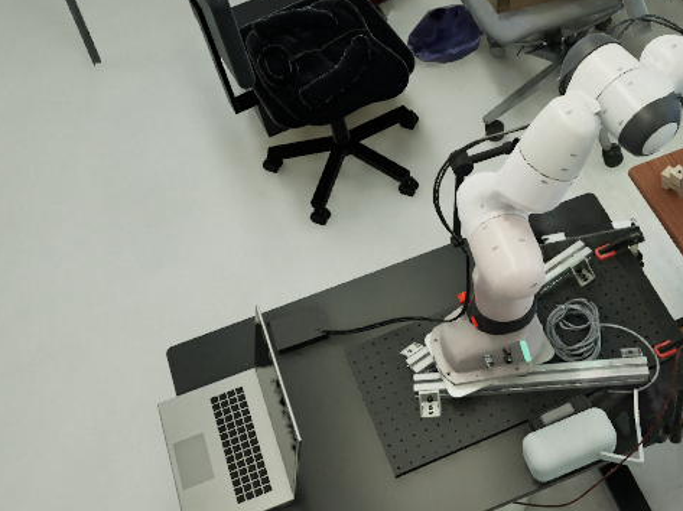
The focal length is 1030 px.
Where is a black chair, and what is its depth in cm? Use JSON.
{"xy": [218, 33], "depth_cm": 262.6}
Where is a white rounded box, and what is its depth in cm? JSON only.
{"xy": [597, 429], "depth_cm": 188.5}
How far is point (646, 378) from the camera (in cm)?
199.6
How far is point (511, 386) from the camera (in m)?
1.996
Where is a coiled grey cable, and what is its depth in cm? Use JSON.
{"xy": [569, 308], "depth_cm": 209.6}
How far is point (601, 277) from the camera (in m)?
2.167
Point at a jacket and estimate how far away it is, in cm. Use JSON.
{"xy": [322, 78], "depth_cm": 283.8}
